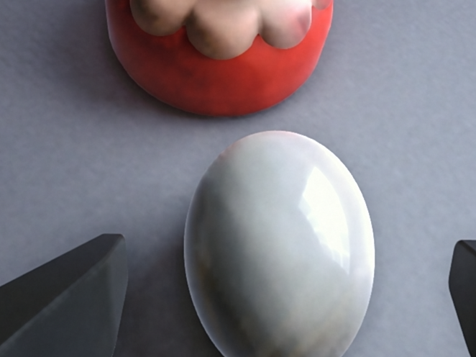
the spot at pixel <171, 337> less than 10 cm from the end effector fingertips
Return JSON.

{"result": true}

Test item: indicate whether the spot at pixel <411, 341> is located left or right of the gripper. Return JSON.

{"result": "right"}

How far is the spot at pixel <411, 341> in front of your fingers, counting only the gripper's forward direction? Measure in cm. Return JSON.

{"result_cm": 1.9}

